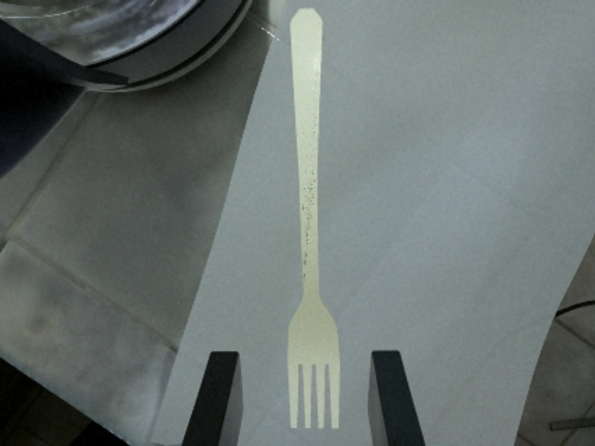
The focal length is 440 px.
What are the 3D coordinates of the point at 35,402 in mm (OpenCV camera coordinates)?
(-698, 478, 1202)

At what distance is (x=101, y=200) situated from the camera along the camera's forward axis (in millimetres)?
217

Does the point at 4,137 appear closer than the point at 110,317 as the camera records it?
Yes

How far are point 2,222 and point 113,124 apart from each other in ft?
0.24

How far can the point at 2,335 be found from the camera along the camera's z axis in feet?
0.71

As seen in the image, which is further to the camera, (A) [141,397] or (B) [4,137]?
(A) [141,397]

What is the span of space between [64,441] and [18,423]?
0.13 m

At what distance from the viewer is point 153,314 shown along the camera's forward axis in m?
0.22

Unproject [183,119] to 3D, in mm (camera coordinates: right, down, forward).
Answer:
(-54, -50, 213)

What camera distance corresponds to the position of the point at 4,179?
0.714 ft

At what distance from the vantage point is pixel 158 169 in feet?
0.70

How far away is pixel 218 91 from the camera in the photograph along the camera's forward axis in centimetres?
21.2

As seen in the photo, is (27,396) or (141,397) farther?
(27,396)

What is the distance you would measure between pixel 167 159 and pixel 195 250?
0.149ft

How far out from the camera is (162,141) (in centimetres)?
21.4

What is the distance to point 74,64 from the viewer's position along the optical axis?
0.14 meters

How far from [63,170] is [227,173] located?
0.08m
